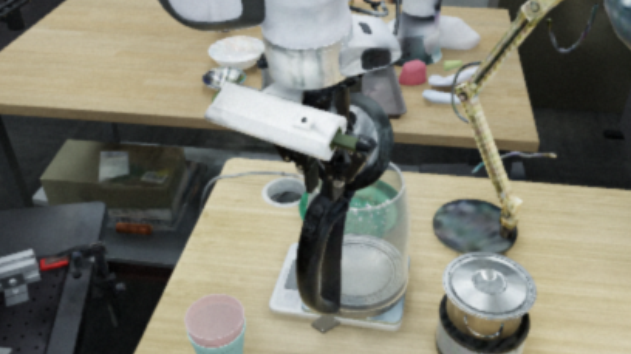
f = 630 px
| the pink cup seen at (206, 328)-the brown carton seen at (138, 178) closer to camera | the pink cup |
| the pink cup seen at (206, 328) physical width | 0.08 m |
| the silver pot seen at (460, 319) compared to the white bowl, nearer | the silver pot |
